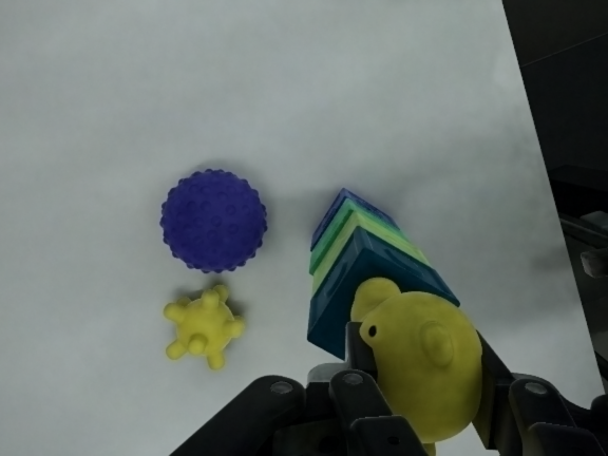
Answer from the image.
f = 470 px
Estimate how far from the lens the blue cube seen at x=331, y=211 is. (Unit: meters) Number only.

0.390

Tell me how far into the scene the yellow knobby toy seen at x=208, y=326 sits, measured from the camera. (Unit: meters) Number only.

0.402

The purple-blue ball seen at x=227, y=233 is how far from the camera? (Unit: meters) Number only.

0.353

